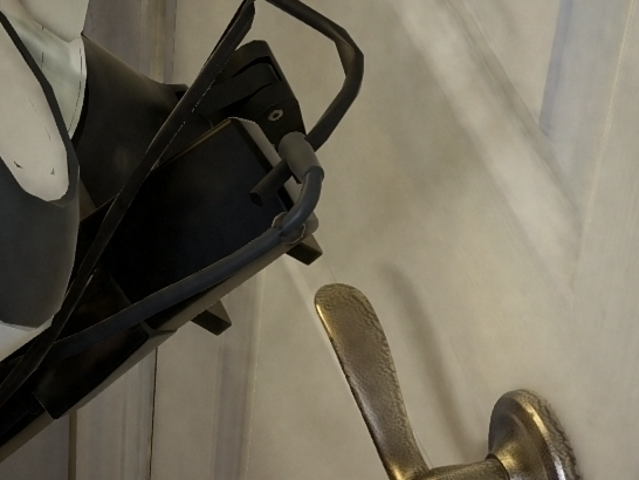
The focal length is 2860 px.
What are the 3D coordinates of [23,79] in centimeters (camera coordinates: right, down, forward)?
(-7.8, -4.3, 75.6)

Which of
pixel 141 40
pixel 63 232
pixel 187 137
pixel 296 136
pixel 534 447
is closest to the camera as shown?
pixel 63 232

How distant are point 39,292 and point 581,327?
0.287m

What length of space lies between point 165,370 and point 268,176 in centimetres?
73.2

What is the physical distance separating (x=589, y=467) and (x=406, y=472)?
0.076m

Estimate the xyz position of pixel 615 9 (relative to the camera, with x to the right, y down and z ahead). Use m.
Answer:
(0.094, -0.073, 0.906)

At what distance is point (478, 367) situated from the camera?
1.070 meters

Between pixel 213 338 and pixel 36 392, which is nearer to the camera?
pixel 36 392

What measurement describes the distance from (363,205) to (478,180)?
5.22 inches

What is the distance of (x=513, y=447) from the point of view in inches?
39.90

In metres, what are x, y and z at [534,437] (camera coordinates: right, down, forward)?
(0.075, 0.069, 1.002)

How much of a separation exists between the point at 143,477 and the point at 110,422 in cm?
3.7

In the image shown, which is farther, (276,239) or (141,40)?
(141,40)

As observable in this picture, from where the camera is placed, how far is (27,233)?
72.1cm

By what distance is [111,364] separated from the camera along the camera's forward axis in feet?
2.704

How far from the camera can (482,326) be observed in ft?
3.463

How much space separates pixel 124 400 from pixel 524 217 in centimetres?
61.8

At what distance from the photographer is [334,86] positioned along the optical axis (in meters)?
1.154

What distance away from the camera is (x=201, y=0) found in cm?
130.3

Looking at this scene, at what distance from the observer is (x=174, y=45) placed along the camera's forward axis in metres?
1.362

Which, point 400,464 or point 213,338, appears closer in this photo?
point 400,464

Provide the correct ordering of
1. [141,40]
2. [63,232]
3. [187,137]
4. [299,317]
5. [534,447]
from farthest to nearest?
[141,40] → [299,317] → [534,447] → [187,137] → [63,232]

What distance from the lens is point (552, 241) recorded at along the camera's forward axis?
0.982 meters
